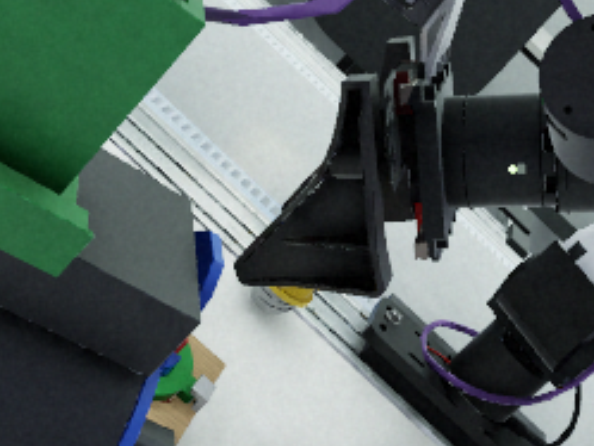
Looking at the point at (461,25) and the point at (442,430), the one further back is the point at (461,25).
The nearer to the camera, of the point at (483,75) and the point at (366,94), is the point at (366,94).
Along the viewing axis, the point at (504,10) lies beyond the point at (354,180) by 68.3 in.
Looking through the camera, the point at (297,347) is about 28.5 in away.
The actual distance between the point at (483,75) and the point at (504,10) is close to 5.8 in.
